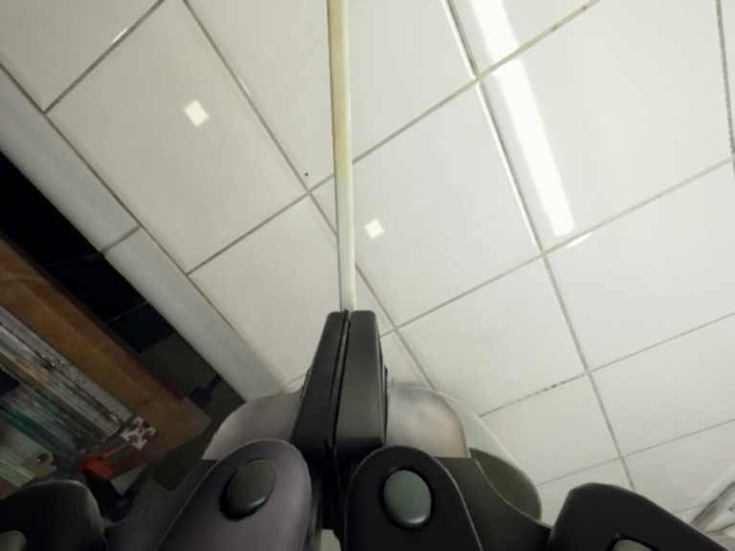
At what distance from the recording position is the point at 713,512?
0.24 metres

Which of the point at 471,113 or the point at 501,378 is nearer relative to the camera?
the point at 471,113

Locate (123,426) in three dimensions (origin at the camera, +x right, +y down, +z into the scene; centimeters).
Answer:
(-40.1, 24.8, 40.3)

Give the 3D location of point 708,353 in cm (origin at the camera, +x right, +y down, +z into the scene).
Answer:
(25.8, 5.9, 18.5)

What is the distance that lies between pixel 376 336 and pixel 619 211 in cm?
19.0

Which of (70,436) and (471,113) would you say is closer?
(471,113)

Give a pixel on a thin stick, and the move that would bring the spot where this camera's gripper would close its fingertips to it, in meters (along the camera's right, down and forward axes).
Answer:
(346, 231), offset (-0.001, -0.030, -0.013)

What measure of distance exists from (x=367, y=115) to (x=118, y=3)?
0.13 m

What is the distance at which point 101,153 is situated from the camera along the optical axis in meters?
0.14

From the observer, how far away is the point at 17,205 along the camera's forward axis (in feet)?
1.47

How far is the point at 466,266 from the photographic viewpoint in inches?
6.46

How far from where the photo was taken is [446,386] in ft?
0.65

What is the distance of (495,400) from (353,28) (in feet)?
0.87

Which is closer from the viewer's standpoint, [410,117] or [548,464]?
[410,117]

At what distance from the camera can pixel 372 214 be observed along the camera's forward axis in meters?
0.15

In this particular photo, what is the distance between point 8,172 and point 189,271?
2.005 ft

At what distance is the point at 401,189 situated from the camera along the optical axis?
0.488 feet

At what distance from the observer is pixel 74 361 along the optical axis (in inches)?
14.45
